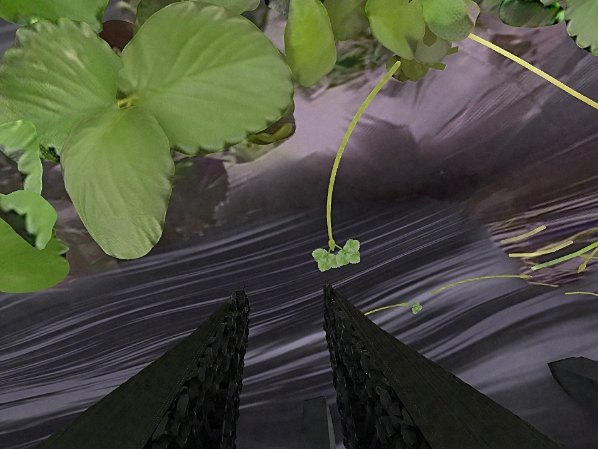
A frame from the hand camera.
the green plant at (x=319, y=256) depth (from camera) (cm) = 24.4
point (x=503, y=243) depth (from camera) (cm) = 49.1
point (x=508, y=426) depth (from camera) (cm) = 3.3
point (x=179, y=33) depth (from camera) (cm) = 11.5
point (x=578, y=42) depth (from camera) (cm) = 17.5
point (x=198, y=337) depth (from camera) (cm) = 5.7
